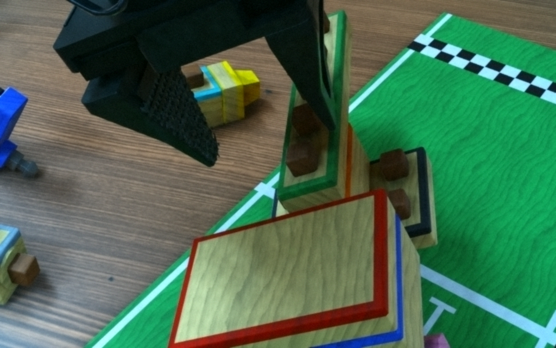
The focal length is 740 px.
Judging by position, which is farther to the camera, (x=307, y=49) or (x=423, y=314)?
(x=423, y=314)

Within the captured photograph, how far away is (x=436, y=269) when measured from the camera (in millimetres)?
425

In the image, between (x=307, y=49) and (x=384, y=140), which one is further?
(x=384, y=140)

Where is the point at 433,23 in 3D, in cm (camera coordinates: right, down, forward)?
(13.1, -12.7, 61.9)

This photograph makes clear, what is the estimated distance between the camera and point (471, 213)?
1.502ft

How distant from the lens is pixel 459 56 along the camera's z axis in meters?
0.583

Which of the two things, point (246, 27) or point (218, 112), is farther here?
point (218, 112)

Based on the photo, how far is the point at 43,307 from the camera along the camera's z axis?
411mm

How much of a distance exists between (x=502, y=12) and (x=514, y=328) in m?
0.339

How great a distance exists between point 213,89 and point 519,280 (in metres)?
0.233

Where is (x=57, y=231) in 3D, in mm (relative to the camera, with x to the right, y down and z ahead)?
(-135, 36, 452)

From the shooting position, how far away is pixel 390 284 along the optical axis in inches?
11.12

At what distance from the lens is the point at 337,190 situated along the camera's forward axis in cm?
36.2

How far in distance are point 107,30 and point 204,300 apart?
0.119 m

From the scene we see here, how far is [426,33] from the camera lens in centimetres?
60.7

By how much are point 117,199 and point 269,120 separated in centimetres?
12.6

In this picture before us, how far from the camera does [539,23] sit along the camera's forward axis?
62.8 cm
